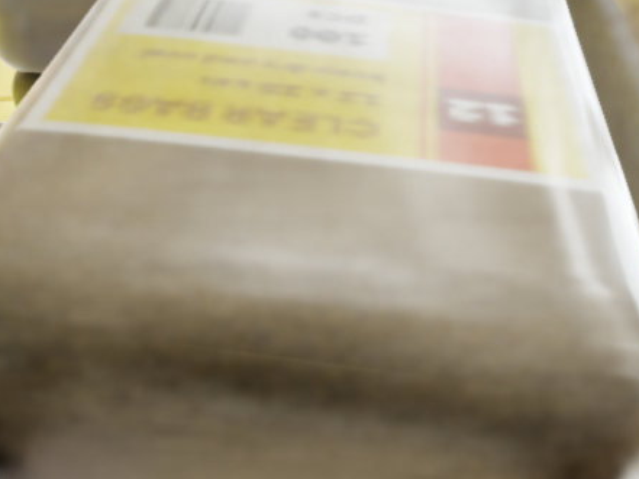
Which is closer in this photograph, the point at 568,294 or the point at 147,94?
the point at 568,294

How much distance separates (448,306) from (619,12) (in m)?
0.11

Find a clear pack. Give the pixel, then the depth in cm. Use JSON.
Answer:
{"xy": [265, 320], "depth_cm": 8.6}

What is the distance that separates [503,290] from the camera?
9.0cm

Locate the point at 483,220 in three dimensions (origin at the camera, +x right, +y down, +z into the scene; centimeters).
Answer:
(2.3, -0.3, 10.0)

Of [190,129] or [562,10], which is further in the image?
[562,10]

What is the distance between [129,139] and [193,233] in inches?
0.99

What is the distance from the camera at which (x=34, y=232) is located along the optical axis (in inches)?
3.67

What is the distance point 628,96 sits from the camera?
0.15m

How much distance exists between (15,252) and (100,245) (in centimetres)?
1.1

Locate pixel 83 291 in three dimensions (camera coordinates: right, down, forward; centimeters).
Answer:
(-3.1, 0.7, 8.8)

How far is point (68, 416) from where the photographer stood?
0.308 ft

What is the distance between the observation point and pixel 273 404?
87mm

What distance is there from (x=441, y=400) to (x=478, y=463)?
12 mm

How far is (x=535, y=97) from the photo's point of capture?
0.13 m

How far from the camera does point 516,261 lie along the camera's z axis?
0.09m

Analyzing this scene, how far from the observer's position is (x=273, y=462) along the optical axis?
0.10 m

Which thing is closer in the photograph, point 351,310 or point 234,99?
point 351,310
